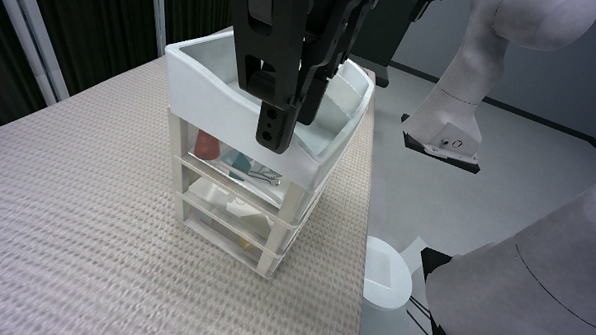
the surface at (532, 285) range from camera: 10.4 inches
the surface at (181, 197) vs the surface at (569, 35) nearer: the surface at (181, 197)
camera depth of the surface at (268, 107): 5.4 inches
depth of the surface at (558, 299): 9.8 inches
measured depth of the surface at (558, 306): 9.8 inches
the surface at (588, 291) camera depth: 9.1 inches
